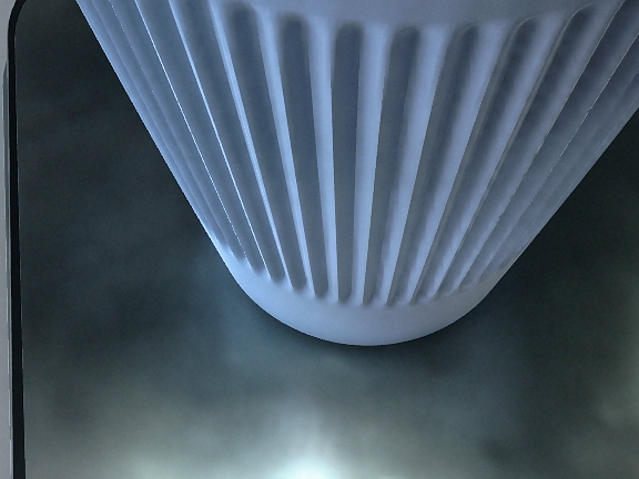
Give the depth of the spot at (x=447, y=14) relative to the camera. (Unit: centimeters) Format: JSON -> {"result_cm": 6.8}
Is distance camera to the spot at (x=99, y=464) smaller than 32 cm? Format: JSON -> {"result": true}
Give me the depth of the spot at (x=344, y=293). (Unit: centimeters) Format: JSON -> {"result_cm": 13.4}
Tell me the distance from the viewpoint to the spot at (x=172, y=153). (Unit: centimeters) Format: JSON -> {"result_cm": 11.4}
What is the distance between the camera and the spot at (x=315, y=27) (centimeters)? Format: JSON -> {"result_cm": 7.2}
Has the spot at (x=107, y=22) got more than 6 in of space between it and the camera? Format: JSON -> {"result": false}
